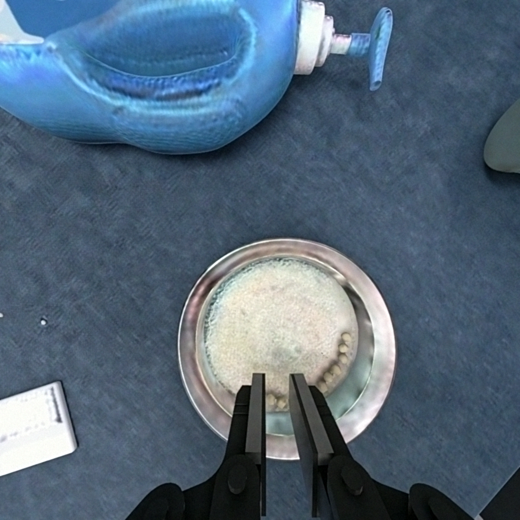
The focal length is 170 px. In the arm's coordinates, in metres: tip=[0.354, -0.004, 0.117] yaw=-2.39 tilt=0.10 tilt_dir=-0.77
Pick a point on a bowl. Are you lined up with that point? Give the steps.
Bowl: pixel (378, 351)
Spot straight below the gripper: (273, 359)
Error right in the image ≈ 0.065 m
Error up in the image ≈ 0.013 m
Image right, in the arm's axes = (cos(yaw), sin(yaw)) = (cos(-2.39), sin(-2.39)) = (-0.731, -0.683)
Image up, in the arm's axes = (-sin(yaw), cos(yaw)) = (0.683, -0.731)
Move = error right × image right + error up × image up = 0.065 × (-0.731, -0.683) + 0.013 × (0.683, -0.731) = (-0.039, -0.054) m
Target = tip + move = (0.354, -0.004) + (-0.039, -0.054) = (0.315, -0.058) m
Distance to move = √((-0.039)² + (-0.054)²) = 0.067 m
Lined up (within 0.02 m)? 0.067 ≥ 0.02, so no
